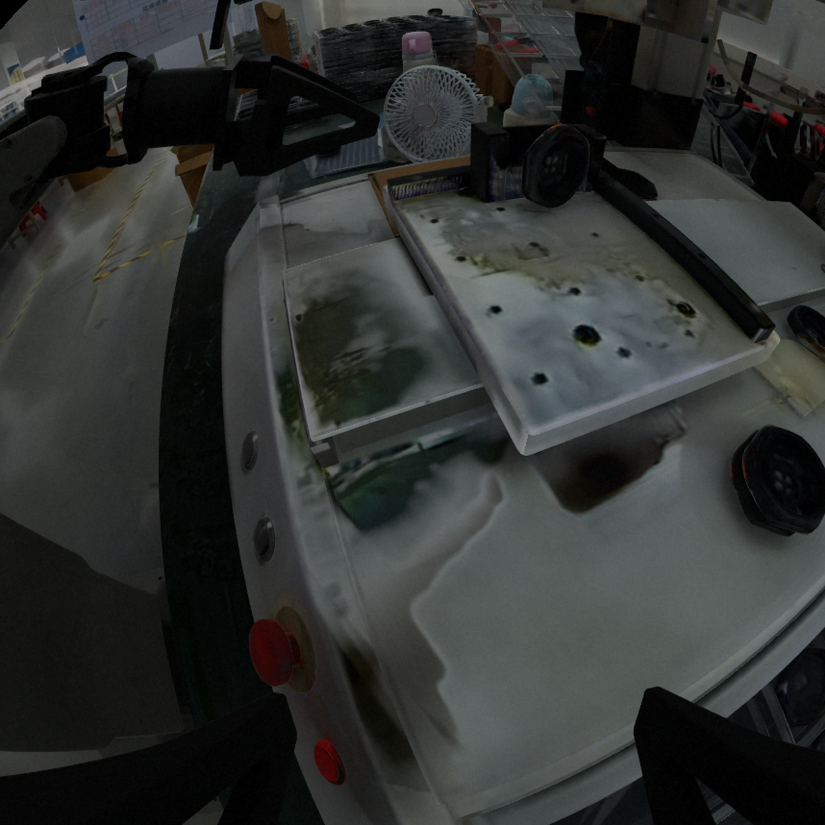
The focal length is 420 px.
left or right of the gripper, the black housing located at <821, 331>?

right

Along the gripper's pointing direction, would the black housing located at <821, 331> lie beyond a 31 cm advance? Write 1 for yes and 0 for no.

0

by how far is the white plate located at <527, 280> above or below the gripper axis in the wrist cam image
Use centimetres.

up by 11.1

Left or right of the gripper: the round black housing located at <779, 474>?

right

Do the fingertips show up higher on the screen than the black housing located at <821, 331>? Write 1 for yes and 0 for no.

0

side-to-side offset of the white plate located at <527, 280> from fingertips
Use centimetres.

right by 2.8

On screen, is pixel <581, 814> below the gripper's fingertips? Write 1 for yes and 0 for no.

1

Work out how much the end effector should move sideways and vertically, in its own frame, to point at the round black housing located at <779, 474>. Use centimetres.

right by 14.5 and up by 2.7

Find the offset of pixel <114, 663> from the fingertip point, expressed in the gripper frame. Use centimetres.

left by 32.5, down by 17.9 and forward by 16.0

